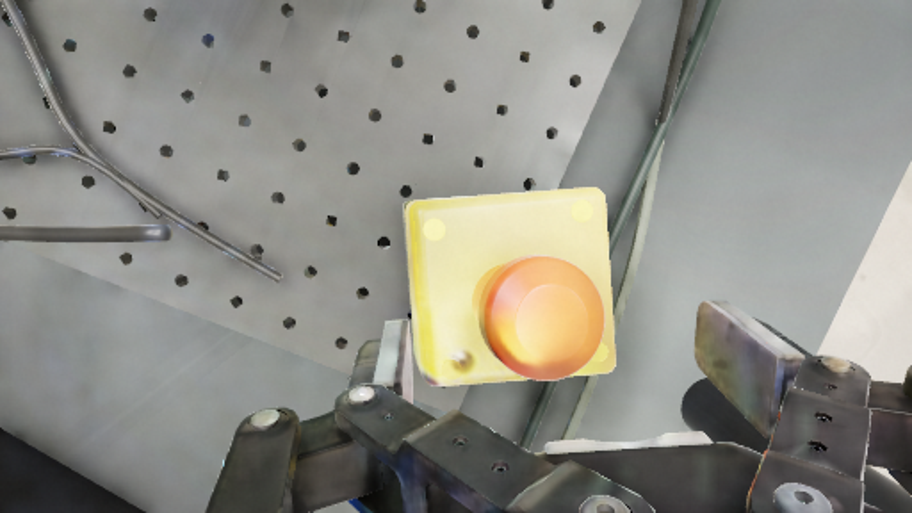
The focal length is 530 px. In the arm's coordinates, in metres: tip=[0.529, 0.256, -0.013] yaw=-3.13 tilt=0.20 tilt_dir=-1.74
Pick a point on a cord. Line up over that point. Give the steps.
Cord: pixel (70, 154)
Where the gripper would land: (529, 304)
Gap right in the image: about -0.181 m
Gap up in the image: about 0.067 m
Image right, in the arm's axes = (cos(yaw), sin(yaw)) = (cos(-3.13), sin(-3.13)) = (-1.000, -0.012)
Image up, in the arm's axes = (-sin(yaw), cos(yaw)) = (0.012, -1.000)
Move = gap right * image right + gap up * image up = -0.181 * (-1.000, -0.012) + 0.067 * (0.012, -1.000) = (0.182, -0.065) m
New position = tip + move = (0.529, 0.256) + (0.182, -0.065) = (0.711, 0.191) m
Distance to move = sqrt(0.182^2 + (-0.065)^2) = 0.193 m
Lined up already (within 0.02 m)? 0.193 >= 0.02, so no
